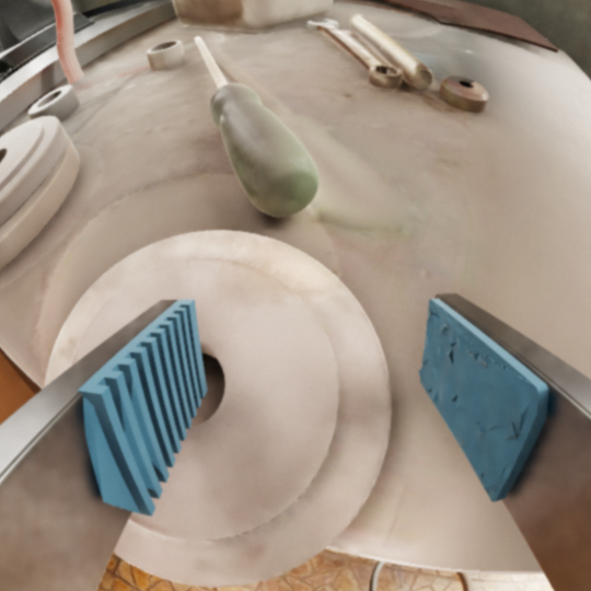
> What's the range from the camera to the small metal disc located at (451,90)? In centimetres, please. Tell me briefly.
Roughly 15.2 centimeters.
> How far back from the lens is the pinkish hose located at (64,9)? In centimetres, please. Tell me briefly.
15.4 centimeters.
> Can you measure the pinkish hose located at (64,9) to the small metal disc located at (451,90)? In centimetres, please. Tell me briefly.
Somewhere around 32.2 centimeters.
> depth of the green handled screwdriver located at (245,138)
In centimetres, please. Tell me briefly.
Looks like 10.4 centimeters.
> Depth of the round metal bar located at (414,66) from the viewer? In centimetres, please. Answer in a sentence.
The depth is 15.5 centimeters.
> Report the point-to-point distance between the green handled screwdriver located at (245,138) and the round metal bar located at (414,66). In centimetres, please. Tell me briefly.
Approximately 13.2 centimeters.
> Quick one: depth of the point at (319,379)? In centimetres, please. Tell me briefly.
Close to 8.0 centimeters.
